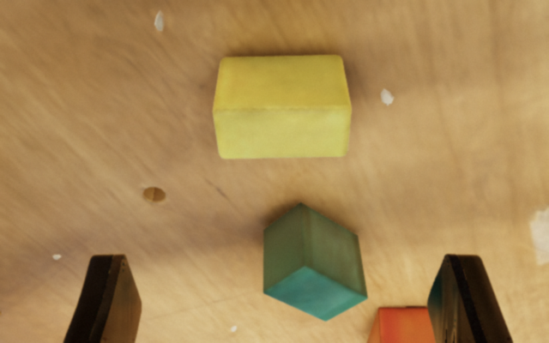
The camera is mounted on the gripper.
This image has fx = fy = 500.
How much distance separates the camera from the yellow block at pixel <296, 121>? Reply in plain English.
Roughly 13.6cm.
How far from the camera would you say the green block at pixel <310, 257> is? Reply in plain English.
Roughly 18.4cm from the viewpoint.
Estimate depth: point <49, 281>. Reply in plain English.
Looks like 24.2cm.
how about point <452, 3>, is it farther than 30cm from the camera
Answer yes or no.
no
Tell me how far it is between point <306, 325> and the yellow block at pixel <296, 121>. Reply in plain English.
Approximately 16.8cm.
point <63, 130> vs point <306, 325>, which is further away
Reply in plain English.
Farther: point <306, 325>
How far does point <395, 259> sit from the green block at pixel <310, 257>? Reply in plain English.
I'd say 6.3cm.
